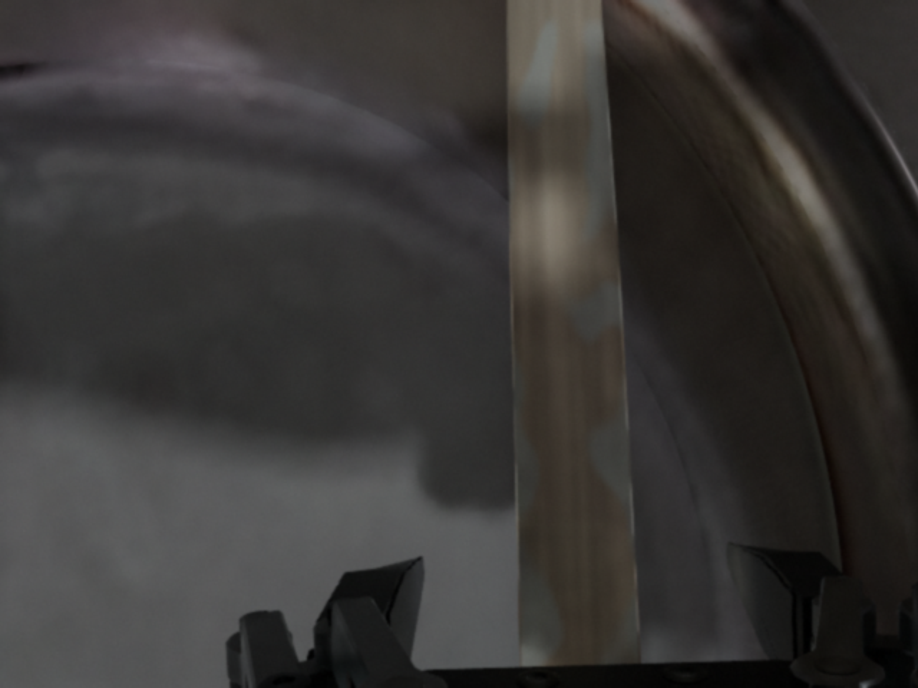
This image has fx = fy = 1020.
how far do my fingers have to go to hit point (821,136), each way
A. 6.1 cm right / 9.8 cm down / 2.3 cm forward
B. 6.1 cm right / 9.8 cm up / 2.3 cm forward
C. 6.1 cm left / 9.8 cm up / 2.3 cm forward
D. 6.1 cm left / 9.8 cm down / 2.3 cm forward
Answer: B
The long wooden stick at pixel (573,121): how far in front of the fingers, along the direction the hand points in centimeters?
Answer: 2.3 cm
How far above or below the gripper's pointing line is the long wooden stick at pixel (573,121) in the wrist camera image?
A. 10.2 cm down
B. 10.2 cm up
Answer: B
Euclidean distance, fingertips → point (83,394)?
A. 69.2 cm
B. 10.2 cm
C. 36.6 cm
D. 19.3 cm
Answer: D
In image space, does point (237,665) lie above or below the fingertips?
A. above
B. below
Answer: B
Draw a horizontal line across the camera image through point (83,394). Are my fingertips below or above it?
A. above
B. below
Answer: B
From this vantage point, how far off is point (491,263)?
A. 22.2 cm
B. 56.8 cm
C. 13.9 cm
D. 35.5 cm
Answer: D
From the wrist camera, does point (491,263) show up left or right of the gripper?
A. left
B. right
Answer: A
